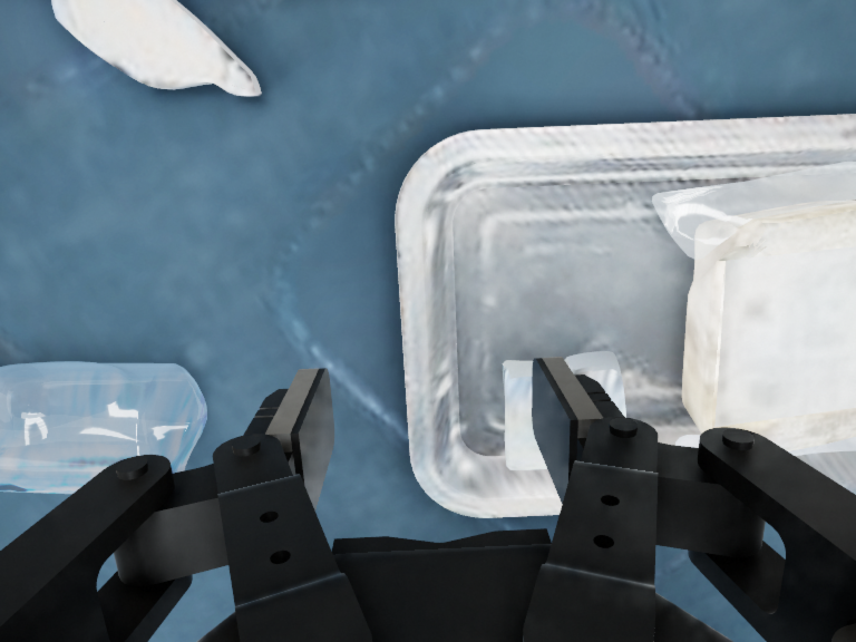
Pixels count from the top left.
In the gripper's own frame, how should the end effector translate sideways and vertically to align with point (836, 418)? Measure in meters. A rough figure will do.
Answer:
Right by 0.18 meters, then down by 0.05 meters
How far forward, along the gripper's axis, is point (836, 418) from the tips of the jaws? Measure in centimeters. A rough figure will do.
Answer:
9 centimeters
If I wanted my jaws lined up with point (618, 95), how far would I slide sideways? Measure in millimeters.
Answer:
Right by 82 millimeters
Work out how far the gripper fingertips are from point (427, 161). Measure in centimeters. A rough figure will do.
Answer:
13 centimeters
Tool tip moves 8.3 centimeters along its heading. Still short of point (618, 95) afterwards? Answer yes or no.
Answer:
Yes
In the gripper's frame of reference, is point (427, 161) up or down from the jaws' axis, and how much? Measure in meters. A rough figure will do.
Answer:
Up by 0.05 meters
